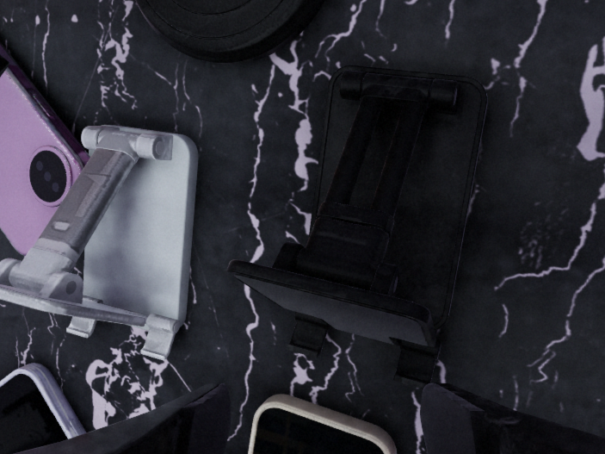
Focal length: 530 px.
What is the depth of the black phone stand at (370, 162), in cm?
22.5
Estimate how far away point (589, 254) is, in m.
0.23
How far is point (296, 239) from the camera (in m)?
0.27
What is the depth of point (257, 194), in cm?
27.2
